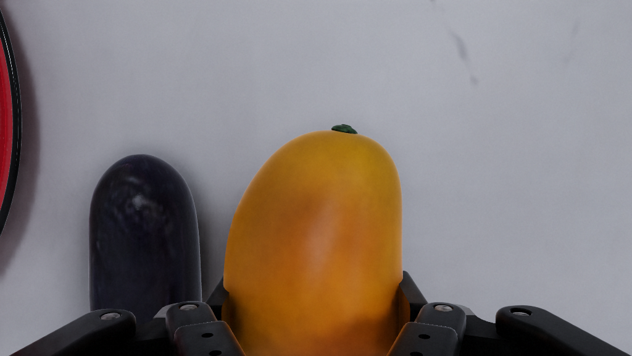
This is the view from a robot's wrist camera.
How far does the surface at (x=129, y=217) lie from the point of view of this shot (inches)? About 7.4 inches from the camera.
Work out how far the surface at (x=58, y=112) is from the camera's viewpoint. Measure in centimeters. Maybe 22.3 centimeters.
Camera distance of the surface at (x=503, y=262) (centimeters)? It's roughly 23.0 centimeters from the lens.
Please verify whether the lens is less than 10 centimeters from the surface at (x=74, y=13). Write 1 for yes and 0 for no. 0
